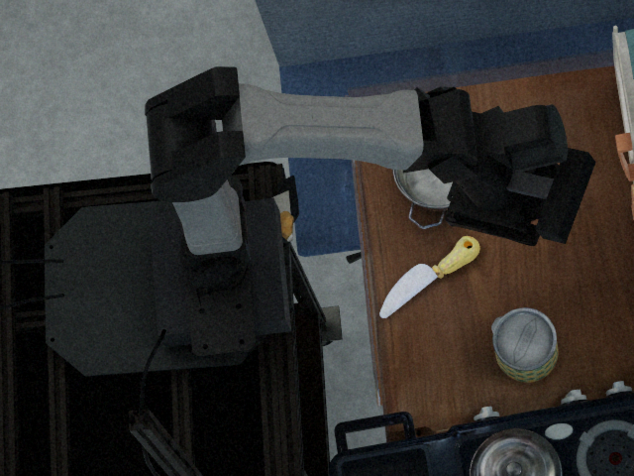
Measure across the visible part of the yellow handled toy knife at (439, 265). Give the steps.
Real size ≈ 12.2 cm
Opposite edges: (383, 303), (477, 241)
Size in pixels = √((477 − 383)² + (303 − 241)²) = 113 px
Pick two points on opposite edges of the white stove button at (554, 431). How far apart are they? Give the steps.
Real size ≈ 2.8 cm
Opposite edges: (544, 431), (572, 431)
Size in pixels = 572 − 544 = 28 px
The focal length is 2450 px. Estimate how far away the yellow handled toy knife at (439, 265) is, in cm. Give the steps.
Depth = focal length × real size / size in pixels = 2450 × 12.2 / 113 = 264.5 cm
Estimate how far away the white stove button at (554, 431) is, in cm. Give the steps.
Depth = focal length × real size / size in pixels = 2450 × 2.8 / 28 = 245.0 cm
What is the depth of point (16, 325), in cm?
277.2
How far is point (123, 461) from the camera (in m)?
2.73
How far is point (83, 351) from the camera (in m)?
2.71
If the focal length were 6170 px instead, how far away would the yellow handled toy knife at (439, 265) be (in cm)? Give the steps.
Depth = focal length × real size / size in pixels = 6170 × 12.2 / 113 = 666.1 cm
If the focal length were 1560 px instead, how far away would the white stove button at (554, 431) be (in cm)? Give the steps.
Depth = focal length × real size / size in pixels = 1560 × 2.8 / 28 = 156.0 cm
